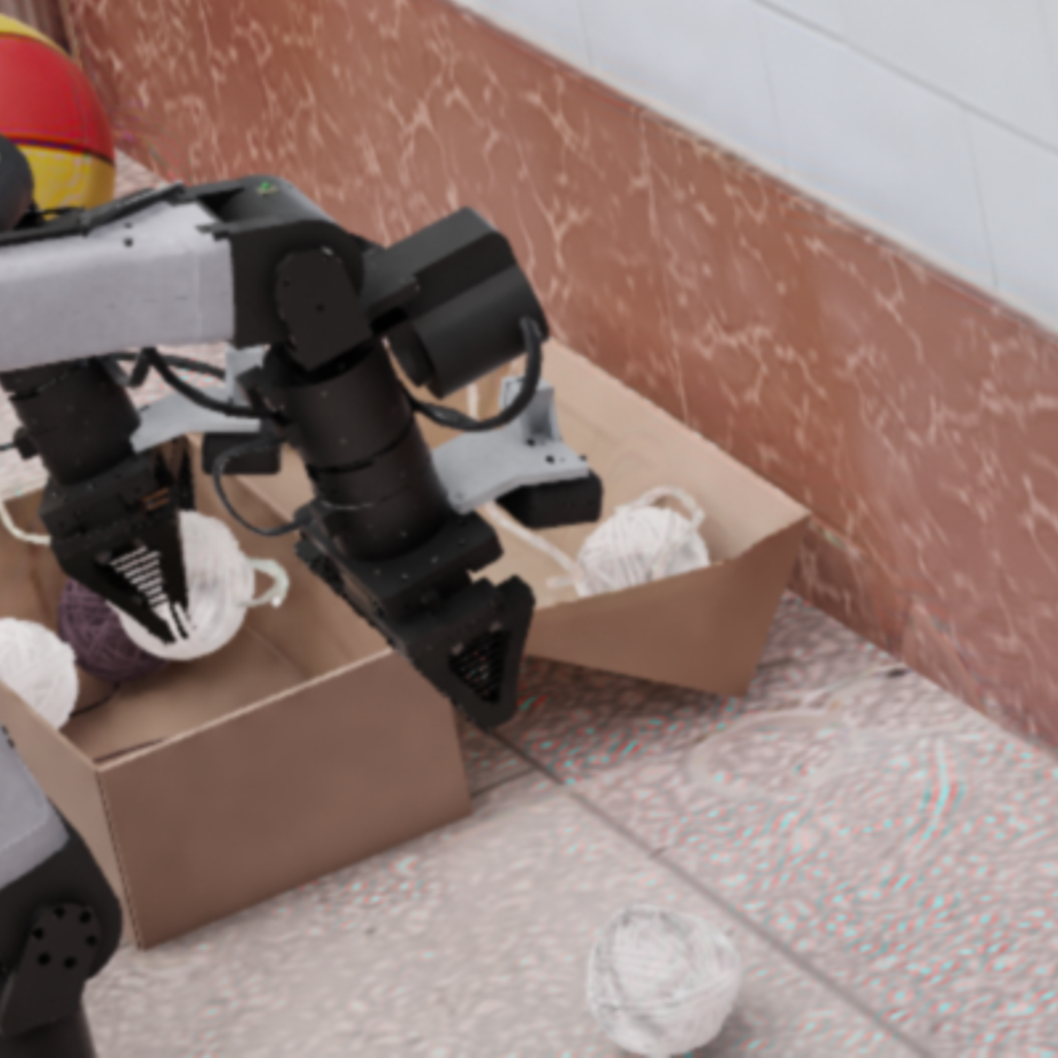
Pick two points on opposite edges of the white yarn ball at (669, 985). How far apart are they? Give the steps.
Physical size ≈ 7.2 cm
Endpoints: (589, 959), (731, 1006)
Apparent size = sqrt((731 - 589)^2 + (1006 - 959)^2) = 150 px
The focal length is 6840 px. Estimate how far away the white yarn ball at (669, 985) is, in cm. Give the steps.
Distance = focal length * physical size / apparent size = 6840 * 7.2 / 150 = 328.3 cm
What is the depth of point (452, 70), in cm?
388.1
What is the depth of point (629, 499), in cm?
372.6
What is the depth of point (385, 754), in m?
3.50
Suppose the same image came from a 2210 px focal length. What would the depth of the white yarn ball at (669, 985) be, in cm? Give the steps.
Distance = focal length * physical size / apparent size = 2210 * 7.2 / 150 = 106.1 cm
